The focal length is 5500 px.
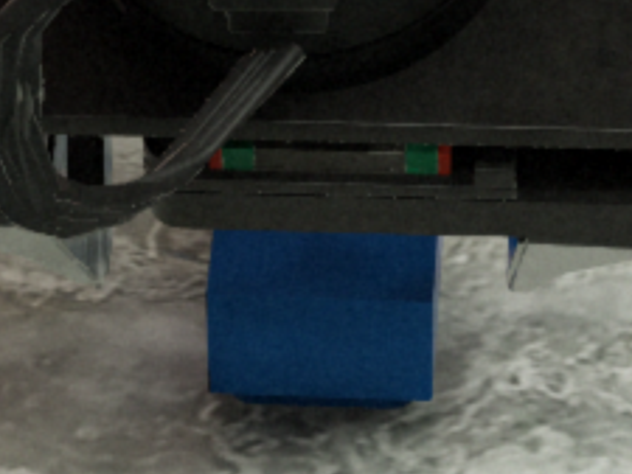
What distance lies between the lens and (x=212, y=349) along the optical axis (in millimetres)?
779

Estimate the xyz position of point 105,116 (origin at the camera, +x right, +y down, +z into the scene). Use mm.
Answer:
(-26, -15, 681)

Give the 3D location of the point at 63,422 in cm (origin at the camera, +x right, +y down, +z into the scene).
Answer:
(-3.6, 2.7, 79.0)

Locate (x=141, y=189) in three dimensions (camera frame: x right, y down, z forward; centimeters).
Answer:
(-2.0, -0.6, 64.7)

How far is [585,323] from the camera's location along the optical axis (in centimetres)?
80.4

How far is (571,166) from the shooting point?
0.696m

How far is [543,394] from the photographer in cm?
79.3

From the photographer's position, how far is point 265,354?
77.9 centimetres

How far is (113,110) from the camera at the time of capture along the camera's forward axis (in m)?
0.681

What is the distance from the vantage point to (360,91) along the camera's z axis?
68.1 cm

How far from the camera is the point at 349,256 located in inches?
30.63

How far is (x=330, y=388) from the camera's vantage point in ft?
2.569
